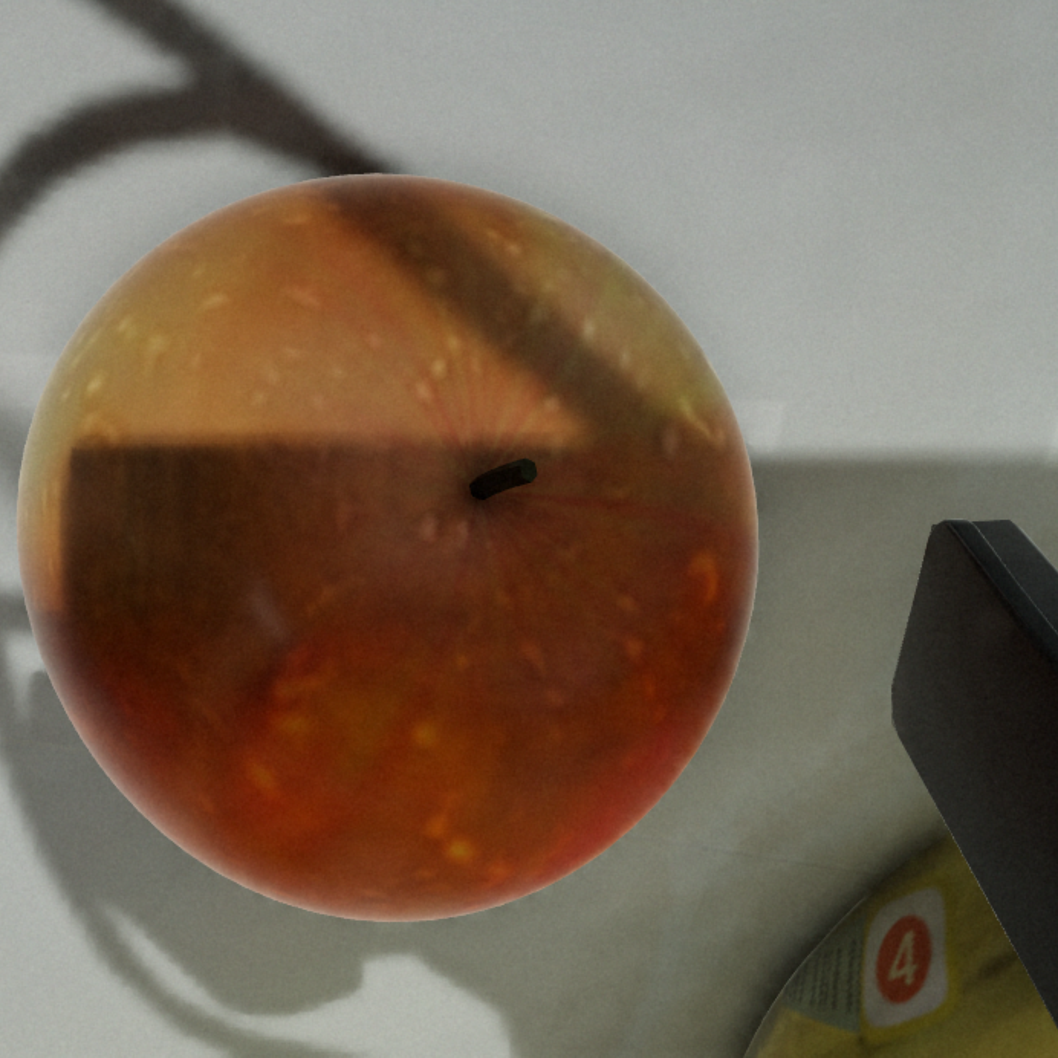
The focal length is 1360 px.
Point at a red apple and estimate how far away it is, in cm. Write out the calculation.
Pixel: (433, 402)
Edge pixels: (122, 275), (654, 807)
Apparent size = sqrt((654 - 122)^2 + (807 - 275)^2) = 752 px
True size: about 6.3 cm
Depth = focal length * true size / apparent size = 1360 * 6.3 / 752 = 11.4 cm
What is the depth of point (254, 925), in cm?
19.6
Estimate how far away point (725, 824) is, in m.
0.189
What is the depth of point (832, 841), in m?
0.191
